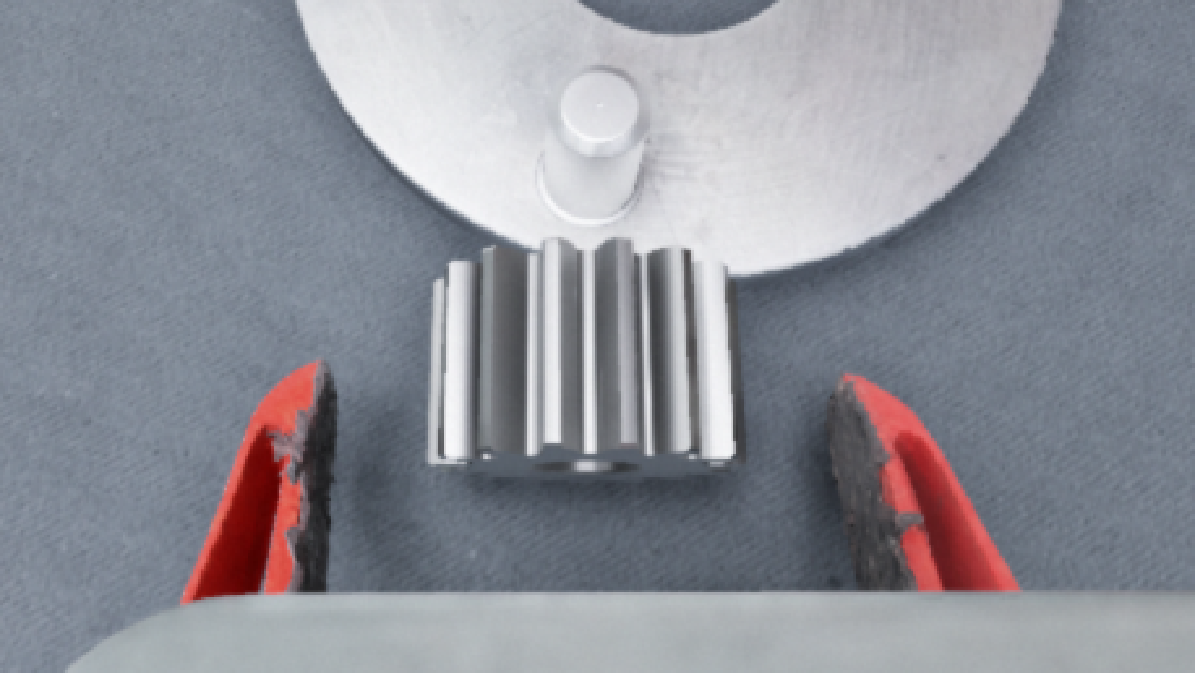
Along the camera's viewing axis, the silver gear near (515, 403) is 0.12 meters out.
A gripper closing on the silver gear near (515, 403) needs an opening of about 0.04 meters.
